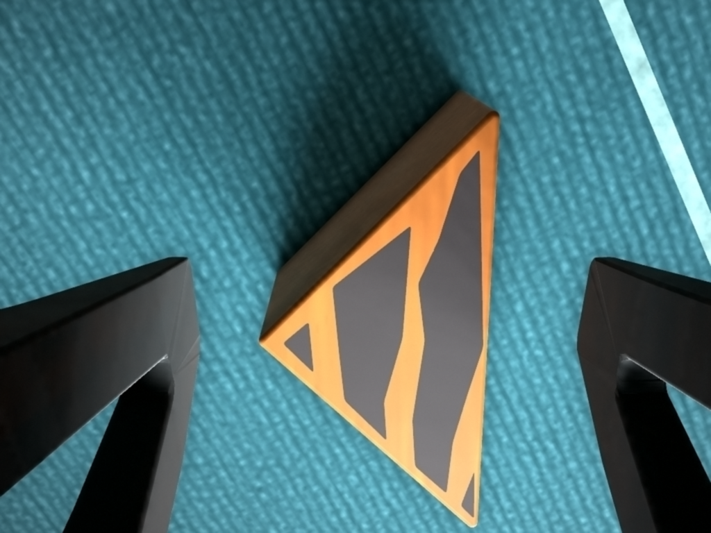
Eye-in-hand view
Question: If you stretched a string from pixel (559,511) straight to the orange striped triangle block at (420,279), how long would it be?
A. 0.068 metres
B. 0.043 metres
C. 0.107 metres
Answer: A. 0.068 metres

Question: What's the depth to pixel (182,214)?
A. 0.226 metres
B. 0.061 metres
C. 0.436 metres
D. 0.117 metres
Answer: D. 0.117 metres

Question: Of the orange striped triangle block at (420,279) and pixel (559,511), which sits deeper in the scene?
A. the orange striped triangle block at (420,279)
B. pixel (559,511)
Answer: B. pixel (559,511)

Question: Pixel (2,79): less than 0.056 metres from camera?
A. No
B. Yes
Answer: A. No

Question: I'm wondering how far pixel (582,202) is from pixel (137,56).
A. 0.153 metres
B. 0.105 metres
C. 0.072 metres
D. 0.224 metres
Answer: C. 0.072 metres

